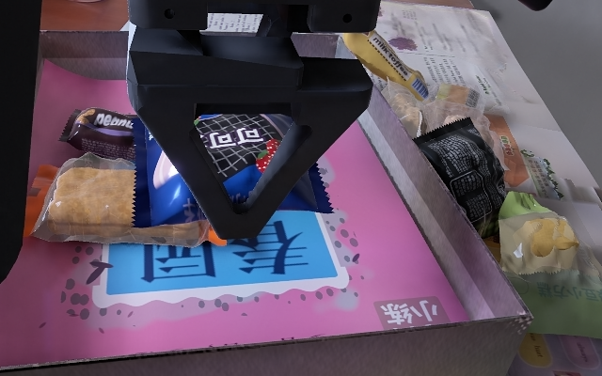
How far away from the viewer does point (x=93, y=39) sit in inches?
17.5 inches

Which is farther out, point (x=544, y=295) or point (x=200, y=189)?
Point (x=544, y=295)

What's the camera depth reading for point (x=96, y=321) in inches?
10.4 inches

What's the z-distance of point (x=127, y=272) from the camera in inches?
11.5 inches

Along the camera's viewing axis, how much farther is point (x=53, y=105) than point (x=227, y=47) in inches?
9.2 inches

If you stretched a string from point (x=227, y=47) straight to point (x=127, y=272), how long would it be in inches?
6.4 inches

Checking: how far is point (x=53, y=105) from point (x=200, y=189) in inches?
9.8 inches

